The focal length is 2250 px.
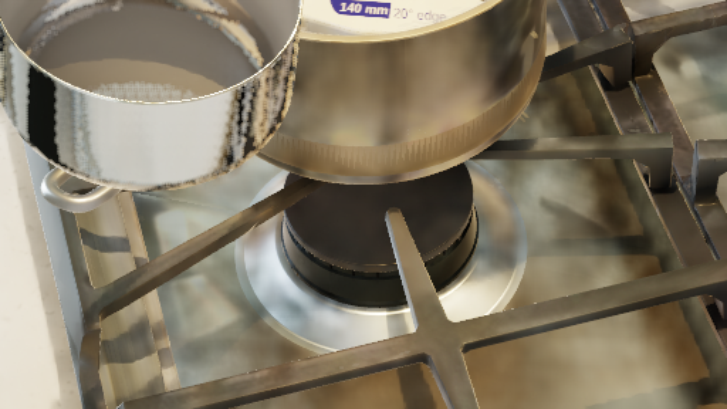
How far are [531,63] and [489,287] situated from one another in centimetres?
11.8

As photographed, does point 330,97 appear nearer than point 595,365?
Yes

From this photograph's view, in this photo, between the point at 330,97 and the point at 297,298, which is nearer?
the point at 330,97

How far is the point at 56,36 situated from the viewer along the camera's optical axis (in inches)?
22.33

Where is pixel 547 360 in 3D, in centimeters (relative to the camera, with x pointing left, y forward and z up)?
(-8.3, 101.8, -7.0)

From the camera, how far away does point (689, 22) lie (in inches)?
41.34

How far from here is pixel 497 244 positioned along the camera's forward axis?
105.6cm

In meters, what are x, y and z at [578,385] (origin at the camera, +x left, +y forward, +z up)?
(-0.096, 1.007, -0.081)

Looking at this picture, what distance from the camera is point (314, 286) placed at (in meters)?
1.034

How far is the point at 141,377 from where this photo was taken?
98.8cm

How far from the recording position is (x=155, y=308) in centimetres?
103.8

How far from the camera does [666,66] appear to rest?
1.137 m

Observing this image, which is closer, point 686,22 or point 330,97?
point 330,97

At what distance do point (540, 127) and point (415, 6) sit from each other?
11.7 cm

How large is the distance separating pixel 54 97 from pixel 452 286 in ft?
1.761

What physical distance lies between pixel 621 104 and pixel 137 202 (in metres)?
0.238

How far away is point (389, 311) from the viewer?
1027 mm
